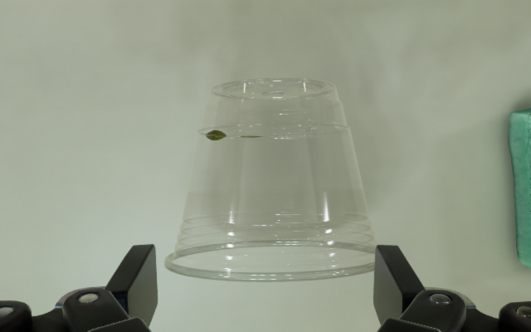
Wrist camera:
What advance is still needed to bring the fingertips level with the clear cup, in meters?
0.020 m
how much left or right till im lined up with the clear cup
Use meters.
right 0.010 m
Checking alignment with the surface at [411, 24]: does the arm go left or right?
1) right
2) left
1
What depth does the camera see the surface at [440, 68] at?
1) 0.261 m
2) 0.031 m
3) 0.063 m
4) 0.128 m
1
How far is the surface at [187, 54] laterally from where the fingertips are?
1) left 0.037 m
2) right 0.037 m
1
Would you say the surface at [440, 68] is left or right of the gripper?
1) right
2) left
1
